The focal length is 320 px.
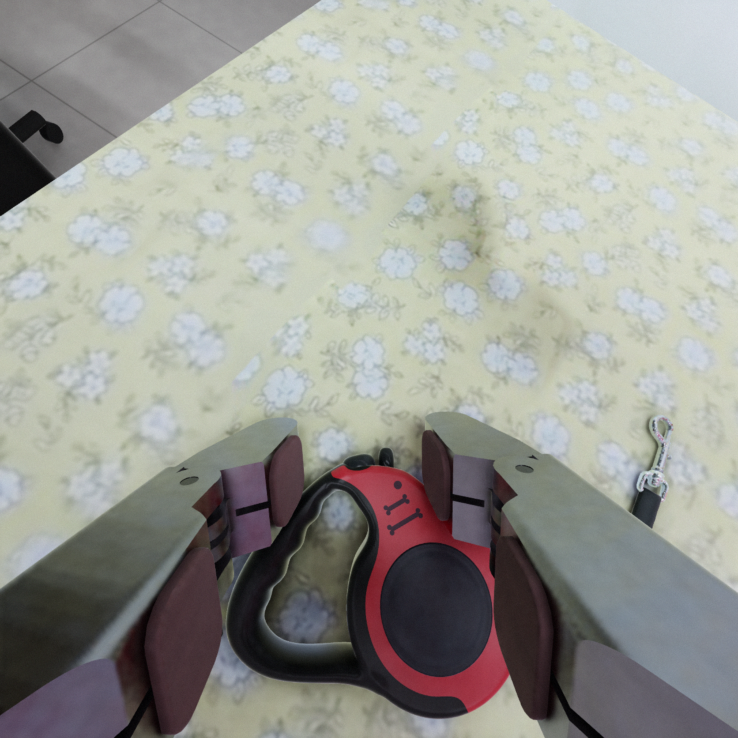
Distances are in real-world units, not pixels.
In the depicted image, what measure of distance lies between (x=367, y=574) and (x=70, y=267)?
0.776 ft

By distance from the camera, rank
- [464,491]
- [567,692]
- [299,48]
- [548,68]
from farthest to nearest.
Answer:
[548,68]
[299,48]
[464,491]
[567,692]

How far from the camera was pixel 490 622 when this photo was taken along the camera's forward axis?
13.2 centimetres

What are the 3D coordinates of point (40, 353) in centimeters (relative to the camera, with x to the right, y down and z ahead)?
(-18.0, -0.9, 17.6)

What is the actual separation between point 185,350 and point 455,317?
6.57 inches

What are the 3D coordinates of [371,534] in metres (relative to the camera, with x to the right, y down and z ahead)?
(0.001, 0.075, 0.145)

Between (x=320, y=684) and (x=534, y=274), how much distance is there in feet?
0.88

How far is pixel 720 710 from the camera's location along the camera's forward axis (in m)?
0.04

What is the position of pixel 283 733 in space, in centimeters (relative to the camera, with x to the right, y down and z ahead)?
(-3.8, 16.4, 14.5)

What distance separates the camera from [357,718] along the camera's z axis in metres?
0.15

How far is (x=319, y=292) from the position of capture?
20.5 centimetres

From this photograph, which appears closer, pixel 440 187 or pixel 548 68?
pixel 440 187

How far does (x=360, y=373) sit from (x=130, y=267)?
15.4 cm

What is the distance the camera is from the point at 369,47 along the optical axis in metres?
0.27

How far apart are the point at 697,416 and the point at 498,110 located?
276 mm

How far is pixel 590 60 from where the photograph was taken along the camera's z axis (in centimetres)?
30.0

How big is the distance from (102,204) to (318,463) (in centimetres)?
21.3

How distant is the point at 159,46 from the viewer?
1.22 m

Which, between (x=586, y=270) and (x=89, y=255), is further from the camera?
(x=586, y=270)

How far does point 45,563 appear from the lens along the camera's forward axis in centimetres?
6.6

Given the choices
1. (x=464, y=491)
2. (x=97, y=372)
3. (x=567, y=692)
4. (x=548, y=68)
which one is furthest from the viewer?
(x=548, y=68)

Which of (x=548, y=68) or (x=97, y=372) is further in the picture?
(x=548, y=68)

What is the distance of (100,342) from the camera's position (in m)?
0.18
